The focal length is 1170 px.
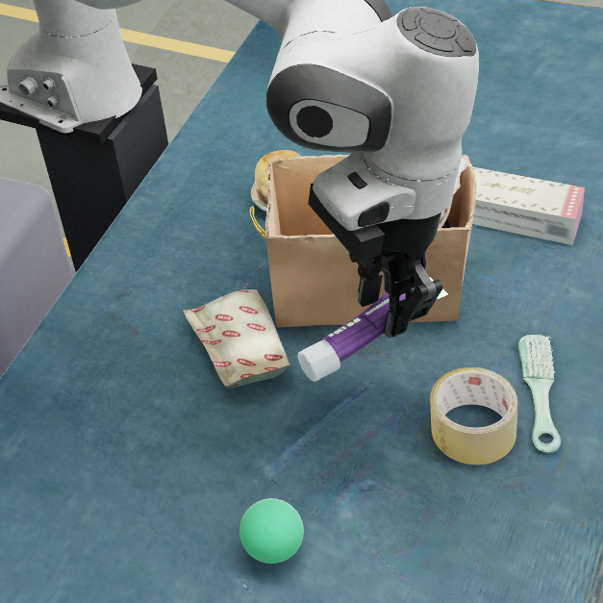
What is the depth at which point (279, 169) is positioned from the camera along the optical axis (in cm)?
140.6

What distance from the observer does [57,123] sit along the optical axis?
1708mm

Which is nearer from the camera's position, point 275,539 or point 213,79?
point 275,539

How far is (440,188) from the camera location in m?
1.060

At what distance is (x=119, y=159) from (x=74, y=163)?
0.086m

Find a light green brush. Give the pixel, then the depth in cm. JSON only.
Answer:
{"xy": [541, 360], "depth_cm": 134.5}

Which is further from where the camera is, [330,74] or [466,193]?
[466,193]

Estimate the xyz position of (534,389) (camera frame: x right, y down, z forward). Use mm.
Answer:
(262, 100, 1332)

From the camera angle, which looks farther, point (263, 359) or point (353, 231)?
point (263, 359)

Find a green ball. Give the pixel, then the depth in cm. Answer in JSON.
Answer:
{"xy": [271, 518], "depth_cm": 116.5}

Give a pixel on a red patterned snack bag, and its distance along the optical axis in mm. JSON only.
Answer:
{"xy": [242, 317], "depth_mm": 1397}

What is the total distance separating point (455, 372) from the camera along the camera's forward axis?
129.4 centimetres

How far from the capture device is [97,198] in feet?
5.968

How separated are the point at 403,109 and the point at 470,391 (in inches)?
16.81

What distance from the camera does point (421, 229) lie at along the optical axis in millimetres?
1097

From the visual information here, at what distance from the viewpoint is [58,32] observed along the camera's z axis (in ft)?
5.318

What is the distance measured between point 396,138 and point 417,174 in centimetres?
4.0

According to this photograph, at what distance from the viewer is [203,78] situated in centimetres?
307.9

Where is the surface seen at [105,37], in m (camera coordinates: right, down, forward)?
(-0.278, -0.373, 1.647)

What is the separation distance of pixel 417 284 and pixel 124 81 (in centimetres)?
75.4
